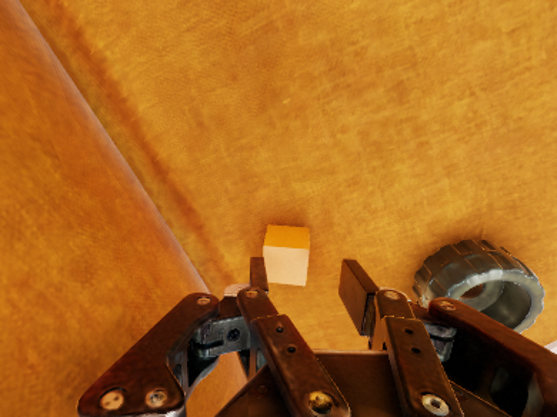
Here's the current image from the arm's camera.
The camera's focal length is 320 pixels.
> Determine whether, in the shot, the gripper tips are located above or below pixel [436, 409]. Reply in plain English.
The gripper tips appear above pixel [436, 409] in the shot.
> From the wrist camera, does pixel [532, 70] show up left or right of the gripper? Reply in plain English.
That's right.
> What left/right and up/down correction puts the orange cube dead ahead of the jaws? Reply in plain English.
Jog 0.8 centimeters left and 1.3 centimeters up.
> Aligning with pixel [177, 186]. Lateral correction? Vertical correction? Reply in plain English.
Correction is 7.1 centimeters left and 4.0 centimeters up.
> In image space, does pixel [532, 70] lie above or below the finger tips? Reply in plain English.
Pixel [532, 70] appears above the finger tips in the picture.
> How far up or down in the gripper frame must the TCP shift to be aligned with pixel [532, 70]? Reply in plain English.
About 10.2 centimeters up.
